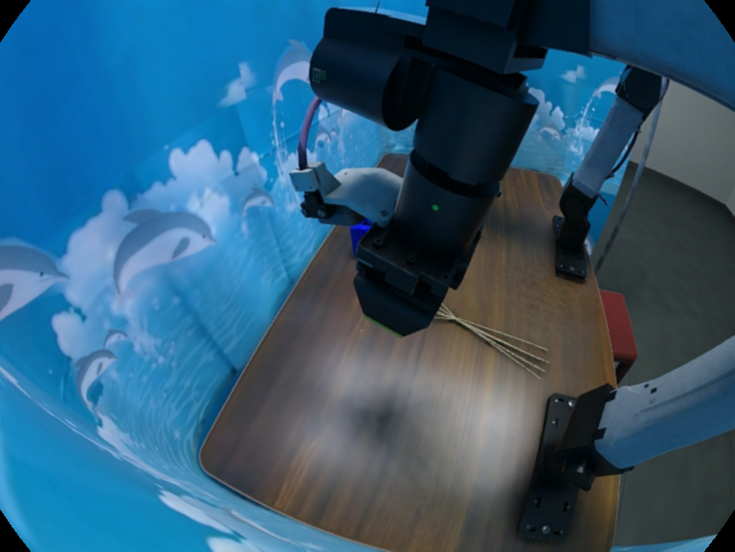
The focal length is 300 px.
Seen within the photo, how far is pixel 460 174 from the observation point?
13.7cm

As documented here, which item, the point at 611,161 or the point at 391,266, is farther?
the point at 611,161

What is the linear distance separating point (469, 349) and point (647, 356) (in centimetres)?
142.9

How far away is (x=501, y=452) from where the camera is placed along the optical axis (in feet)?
1.030

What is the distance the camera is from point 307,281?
0.566 meters

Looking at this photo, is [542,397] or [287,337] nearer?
[542,397]

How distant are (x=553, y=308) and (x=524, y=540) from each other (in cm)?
37.9

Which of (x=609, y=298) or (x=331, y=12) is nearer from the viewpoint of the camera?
(x=331, y=12)

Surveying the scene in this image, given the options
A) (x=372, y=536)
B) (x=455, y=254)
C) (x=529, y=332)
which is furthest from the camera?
(x=529, y=332)

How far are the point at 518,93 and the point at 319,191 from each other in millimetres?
147

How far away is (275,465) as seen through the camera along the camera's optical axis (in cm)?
33.0

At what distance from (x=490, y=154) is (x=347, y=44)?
0.328ft

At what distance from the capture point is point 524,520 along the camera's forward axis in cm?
23.1

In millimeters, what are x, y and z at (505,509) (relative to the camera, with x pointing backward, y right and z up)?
(-260, 168, -284)

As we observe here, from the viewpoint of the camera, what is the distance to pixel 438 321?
0.473 metres

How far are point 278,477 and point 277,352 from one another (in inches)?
7.90

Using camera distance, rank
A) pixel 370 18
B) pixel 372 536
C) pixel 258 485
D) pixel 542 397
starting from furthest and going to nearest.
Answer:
pixel 542 397 → pixel 258 485 → pixel 372 536 → pixel 370 18

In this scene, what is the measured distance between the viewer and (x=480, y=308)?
48.2cm

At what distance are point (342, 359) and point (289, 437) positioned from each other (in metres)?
0.141

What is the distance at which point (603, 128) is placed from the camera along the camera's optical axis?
35.3cm

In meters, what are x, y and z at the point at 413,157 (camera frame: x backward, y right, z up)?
(-0.162, 0.027, 0.068)

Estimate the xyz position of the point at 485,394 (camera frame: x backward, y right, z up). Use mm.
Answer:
(-376, 166, -166)

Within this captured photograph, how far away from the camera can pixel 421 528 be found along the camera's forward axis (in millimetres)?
261
